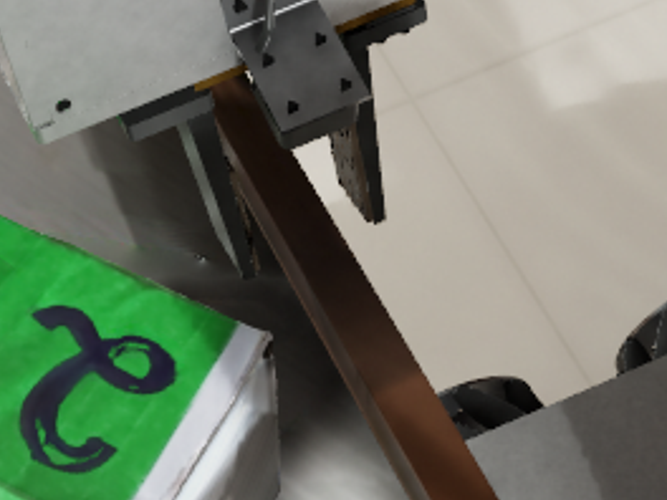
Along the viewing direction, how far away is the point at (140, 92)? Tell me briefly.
0.469 m, roughly.

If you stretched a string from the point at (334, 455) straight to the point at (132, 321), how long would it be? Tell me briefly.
Around 0.107 m, point to point.

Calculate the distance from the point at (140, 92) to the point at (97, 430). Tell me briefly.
Best guess: 0.094 m.

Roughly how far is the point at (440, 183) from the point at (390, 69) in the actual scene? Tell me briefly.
About 0.161 m.

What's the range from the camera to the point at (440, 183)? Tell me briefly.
1.796 m.

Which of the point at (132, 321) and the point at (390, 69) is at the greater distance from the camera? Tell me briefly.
The point at (390, 69) is more distant.

